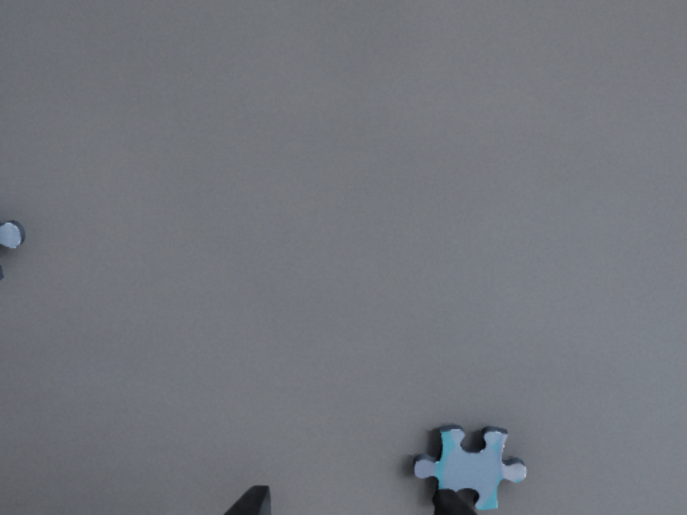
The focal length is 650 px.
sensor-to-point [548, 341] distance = 13.6 cm.
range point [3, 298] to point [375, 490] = 9.1 cm.
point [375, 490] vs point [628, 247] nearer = Point [628, 247].
